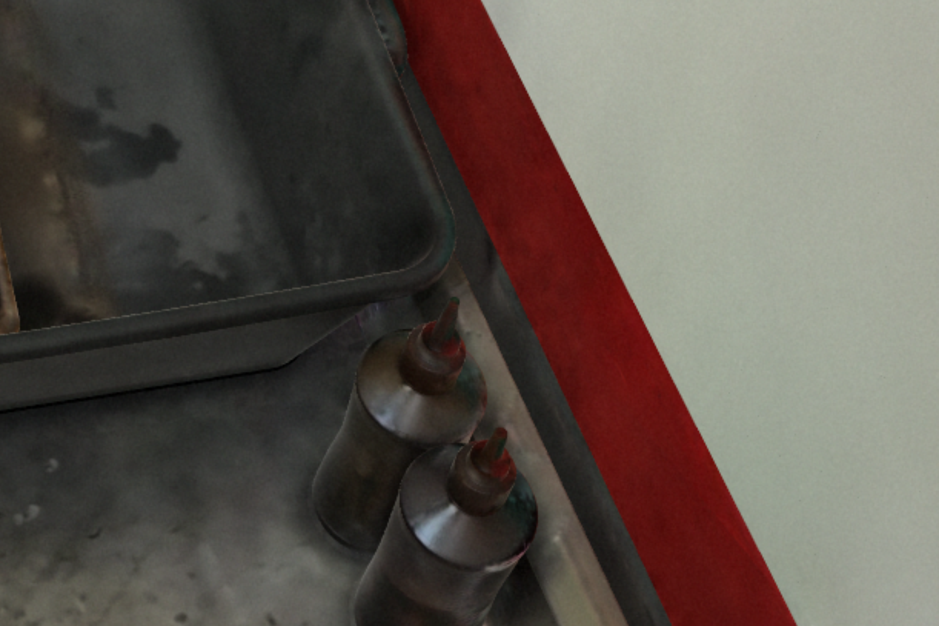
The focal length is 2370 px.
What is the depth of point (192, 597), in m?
1.178
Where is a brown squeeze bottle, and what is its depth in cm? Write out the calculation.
Position in the image: (440, 619)
Edge pixels: (384, 533), (499, 589)
Size in pixels = sqrt((499 - 384)**2 + (589 - 533)**2) = 128 px
Real size ~ 5.9 cm
Distance = focal length * real size / size in pixels = 2370 * 5.9 / 128 = 109.2 cm
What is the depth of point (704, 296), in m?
1.033
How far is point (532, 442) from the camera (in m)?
1.156
